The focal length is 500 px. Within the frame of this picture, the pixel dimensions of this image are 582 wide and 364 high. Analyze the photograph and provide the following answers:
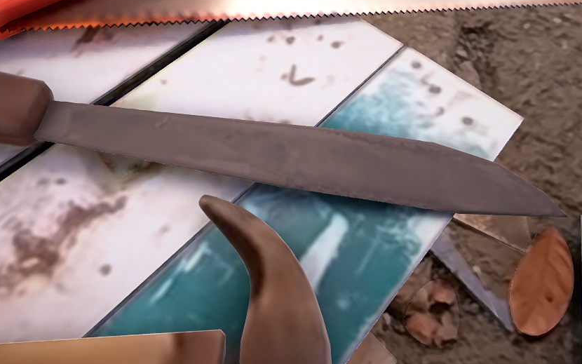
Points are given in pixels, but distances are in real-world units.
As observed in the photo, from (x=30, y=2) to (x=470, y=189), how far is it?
23.4cm

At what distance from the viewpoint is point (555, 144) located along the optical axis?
71.0 cm

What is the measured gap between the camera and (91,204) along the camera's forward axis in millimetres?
216

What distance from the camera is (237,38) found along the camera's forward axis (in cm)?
27.6

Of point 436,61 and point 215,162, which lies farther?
point 436,61

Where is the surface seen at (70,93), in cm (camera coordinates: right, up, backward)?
(-10.9, 4.4, -24.4)

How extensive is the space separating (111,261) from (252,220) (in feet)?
0.20

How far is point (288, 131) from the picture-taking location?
235 millimetres

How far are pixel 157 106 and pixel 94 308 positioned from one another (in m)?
0.10

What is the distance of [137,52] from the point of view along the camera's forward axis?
0.862 ft

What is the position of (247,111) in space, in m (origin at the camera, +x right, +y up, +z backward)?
(-0.022, 0.035, -0.251)

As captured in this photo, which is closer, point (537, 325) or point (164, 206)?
point (164, 206)

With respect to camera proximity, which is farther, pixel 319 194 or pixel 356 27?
pixel 356 27

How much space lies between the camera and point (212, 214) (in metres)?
0.20

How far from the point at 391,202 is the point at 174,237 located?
96mm

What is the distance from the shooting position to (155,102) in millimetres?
248

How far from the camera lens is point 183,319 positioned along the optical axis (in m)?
0.20
